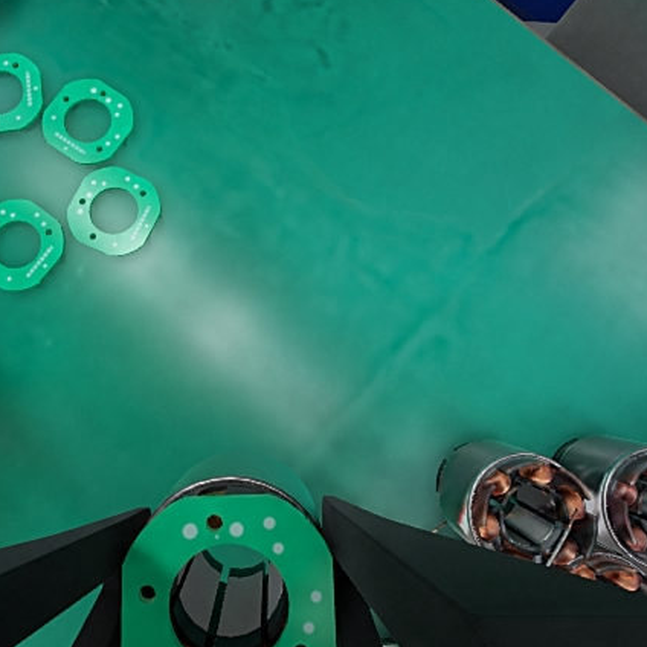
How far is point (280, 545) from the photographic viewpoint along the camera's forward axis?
0.079 metres

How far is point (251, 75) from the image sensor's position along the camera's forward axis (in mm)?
202

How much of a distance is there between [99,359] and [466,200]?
191 mm

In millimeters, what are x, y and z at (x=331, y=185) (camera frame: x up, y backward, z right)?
(68, -201, 3)

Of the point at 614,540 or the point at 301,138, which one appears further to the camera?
the point at 301,138

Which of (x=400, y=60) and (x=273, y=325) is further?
(x=400, y=60)

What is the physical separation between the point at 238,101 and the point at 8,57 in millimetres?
116

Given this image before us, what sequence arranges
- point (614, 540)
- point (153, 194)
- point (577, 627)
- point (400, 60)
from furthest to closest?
point (400, 60) > point (153, 194) > point (614, 540) > point (577, 627)

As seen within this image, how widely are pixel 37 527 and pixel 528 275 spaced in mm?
253

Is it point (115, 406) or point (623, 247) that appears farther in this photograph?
point (623, 247)

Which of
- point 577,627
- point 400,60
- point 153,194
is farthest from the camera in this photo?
point 400,60

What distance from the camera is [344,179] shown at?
0.203 meters

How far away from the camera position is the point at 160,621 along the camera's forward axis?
0.245 ft

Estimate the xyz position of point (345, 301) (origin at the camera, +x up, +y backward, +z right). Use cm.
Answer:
(1.1, -19.6, 0.9)

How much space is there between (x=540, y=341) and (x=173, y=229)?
0.598ft

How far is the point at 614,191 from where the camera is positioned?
0.722ft

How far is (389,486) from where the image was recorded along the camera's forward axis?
0.622 ft

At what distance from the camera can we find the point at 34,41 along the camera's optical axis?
0.189 meters

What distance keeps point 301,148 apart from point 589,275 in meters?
0.152

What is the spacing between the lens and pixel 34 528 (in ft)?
0.546

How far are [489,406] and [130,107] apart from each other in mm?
223

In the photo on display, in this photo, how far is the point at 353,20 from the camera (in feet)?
0.698

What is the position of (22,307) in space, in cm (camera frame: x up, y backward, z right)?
(0.8, -17.5, -14.1)
